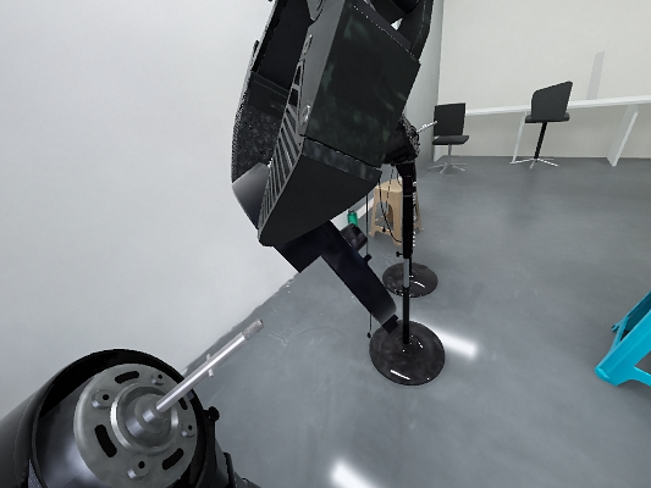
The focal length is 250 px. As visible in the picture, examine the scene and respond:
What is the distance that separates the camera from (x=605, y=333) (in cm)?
121.6

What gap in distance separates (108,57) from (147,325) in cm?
112.7

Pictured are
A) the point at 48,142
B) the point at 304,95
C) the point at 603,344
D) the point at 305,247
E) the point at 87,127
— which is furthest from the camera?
the point at 603,344

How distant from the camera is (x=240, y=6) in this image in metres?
1.343

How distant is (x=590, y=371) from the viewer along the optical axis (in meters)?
1.083

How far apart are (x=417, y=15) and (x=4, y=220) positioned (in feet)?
4.367

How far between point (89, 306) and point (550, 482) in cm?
184.9

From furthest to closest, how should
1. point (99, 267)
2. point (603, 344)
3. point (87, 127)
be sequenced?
point (603, 344) > point (99, 267) > point (87, 127)

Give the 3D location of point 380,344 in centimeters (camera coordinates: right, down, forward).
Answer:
(31.5, 55.5, 137.3)

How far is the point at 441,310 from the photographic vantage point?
1.533 metres

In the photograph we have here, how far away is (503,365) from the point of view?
1.181 m

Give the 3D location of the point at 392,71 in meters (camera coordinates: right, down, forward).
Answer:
(0.019, -0.048, 0.068)

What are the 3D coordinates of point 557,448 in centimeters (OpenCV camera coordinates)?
(88.0, 76.9, 89.0)

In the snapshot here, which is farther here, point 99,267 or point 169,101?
point 169,101

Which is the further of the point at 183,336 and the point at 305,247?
the point at 183,336

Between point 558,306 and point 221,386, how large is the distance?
1.966 m

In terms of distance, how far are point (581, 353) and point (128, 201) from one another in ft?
7.283

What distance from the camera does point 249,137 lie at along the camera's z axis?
172 mm

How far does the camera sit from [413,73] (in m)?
0.071

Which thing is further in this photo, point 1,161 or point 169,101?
point 169,101

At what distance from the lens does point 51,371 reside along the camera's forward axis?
104.4 cm

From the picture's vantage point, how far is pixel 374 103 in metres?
0.069

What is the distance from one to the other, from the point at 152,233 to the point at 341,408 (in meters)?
1.191
